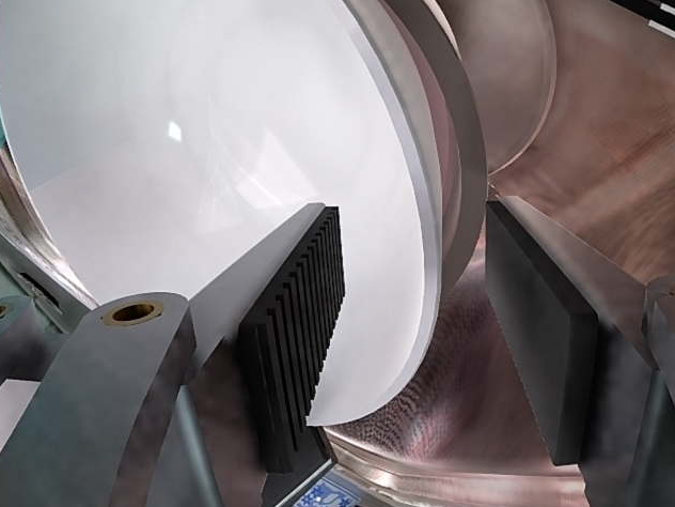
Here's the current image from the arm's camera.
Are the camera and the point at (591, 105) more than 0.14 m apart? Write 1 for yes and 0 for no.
1
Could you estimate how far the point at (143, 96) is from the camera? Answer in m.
0.223 m.
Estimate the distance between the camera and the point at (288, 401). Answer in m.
0.061 m.
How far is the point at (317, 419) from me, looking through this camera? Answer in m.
About 0.177 m.
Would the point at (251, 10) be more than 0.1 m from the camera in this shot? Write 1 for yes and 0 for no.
1
